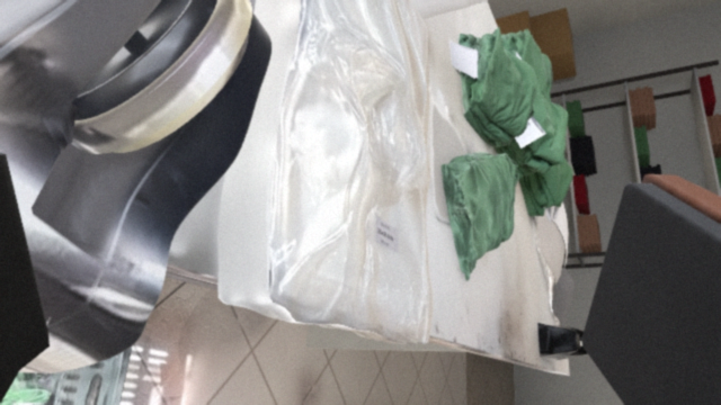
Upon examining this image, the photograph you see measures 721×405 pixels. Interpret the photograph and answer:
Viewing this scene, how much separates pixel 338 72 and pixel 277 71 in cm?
5.7

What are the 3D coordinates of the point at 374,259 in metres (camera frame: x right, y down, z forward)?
(0.011, 0.045, 0.397)

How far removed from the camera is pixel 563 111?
3.628ft

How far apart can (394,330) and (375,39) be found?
24.7 cm

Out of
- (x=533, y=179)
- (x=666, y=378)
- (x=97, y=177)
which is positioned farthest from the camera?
(x=533, y=179)

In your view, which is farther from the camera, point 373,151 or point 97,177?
point 373,151

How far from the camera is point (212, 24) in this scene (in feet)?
0.543

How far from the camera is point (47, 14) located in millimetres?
153

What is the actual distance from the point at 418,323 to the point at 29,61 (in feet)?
1.256

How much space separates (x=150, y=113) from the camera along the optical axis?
16.2cm

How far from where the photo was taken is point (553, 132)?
1.055 m

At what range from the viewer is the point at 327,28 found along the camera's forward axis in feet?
1.209

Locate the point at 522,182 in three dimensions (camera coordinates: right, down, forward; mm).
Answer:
(398, -49, 1248)

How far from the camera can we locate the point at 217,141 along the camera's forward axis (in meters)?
0.204

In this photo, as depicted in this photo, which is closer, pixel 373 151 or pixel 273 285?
pixel 273 285

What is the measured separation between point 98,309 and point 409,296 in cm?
32.2

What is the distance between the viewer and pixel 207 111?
0.198 meters
